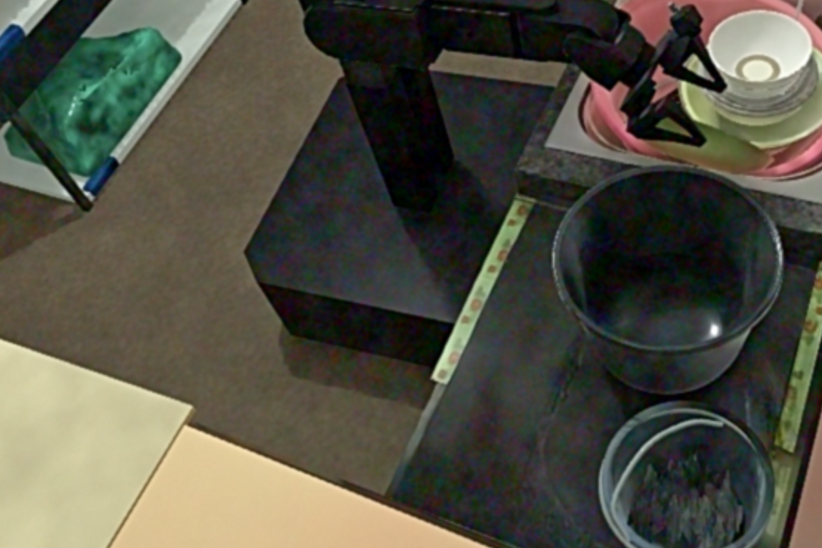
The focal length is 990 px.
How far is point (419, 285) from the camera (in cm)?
186.3
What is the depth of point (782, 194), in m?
1.18
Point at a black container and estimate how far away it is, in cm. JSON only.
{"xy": [671, 316], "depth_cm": 115.5}
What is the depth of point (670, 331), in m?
1.14
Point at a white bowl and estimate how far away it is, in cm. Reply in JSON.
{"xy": [770, 45], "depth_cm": 136.3}
